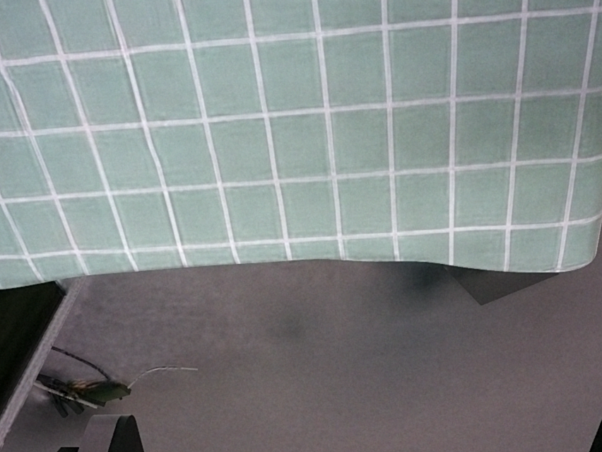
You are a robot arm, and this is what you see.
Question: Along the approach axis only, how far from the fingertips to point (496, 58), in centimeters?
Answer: 29.6 centimeters

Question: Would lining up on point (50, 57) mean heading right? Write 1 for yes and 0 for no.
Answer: 0

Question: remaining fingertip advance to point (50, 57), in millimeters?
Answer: 305 millimeters

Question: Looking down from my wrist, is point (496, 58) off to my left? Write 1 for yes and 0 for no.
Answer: 0

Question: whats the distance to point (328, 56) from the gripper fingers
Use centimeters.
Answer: 30.3 centimeters

